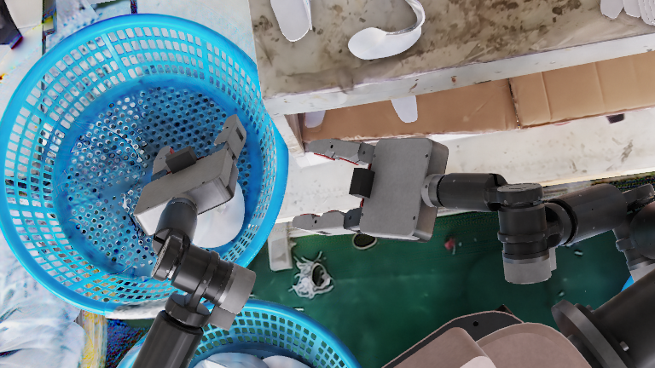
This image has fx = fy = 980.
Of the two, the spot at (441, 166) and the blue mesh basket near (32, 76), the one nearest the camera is the spot at (441, 166).
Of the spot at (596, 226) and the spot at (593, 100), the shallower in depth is the spot at (596, 226).
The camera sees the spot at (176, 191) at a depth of 141 centimetres.
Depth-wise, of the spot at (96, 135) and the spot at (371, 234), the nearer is the spot at (371, 234).
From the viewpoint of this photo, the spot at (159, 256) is 128 centimetres away.
